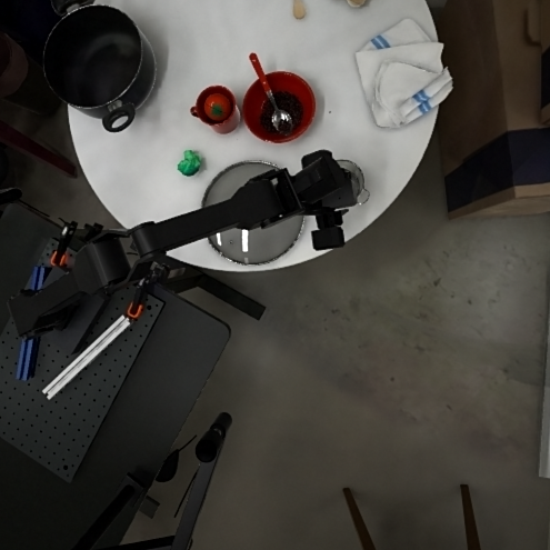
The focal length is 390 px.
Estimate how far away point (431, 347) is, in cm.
156.3
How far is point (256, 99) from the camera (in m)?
0.912
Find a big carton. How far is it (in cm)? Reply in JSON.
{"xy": [489, 13], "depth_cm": 109.8}
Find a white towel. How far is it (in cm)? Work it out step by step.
Pixel: (402, 63)
Endpoints: (378, 35), (426, 112)
Apparent size = √((426 − 378)² + (112 − 35)²) = 91 px
True size ≈ 20.6 cm
Depth = focal length × true size ÷ apparent size = 390 × 20.6 ÷ 91 = 88.3 cm
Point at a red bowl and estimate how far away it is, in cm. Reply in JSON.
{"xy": [259, 95], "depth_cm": 91.2}
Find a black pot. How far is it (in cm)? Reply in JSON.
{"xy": [88, 66], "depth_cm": 100.3}
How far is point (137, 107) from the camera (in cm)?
94.9
